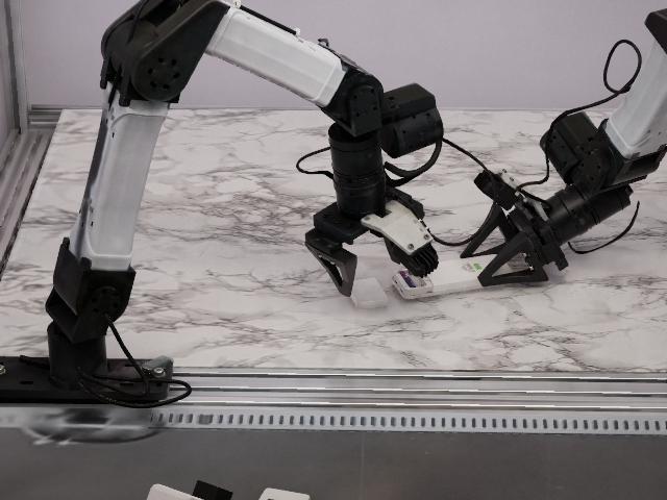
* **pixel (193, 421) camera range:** 2.28 m
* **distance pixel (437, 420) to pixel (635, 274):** 0.41 m
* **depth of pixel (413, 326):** 2.46 m
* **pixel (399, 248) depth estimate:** 2.38 m
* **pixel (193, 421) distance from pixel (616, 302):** 0.54 m
